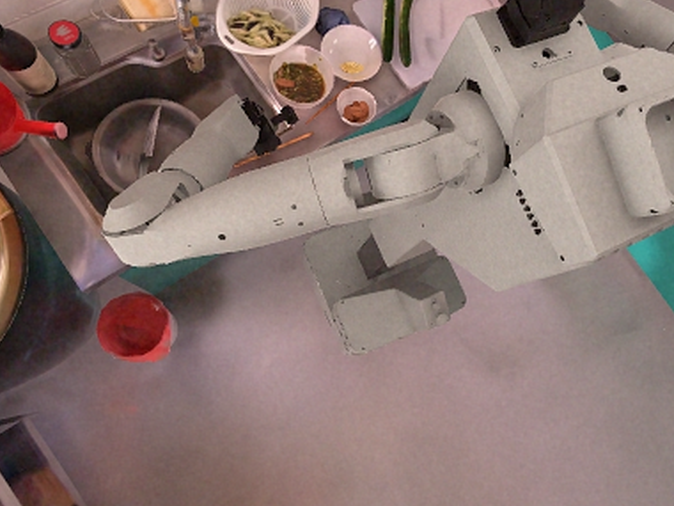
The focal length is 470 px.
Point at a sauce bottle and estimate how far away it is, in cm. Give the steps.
Pixel: (31, 68)
Edge pixels: (1, 39), (54, 92)
Span in pixels = √((54 - 1)² + (92 - 39)²) = 75 px
Physical span ≈ 18.5 cm
Distance from the camera = focal length · physical span / span in pixels = 470 · 18.5 / 75 = 115.9 cm
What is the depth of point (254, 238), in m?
0.693
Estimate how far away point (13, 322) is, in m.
1.069
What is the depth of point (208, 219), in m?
0.674
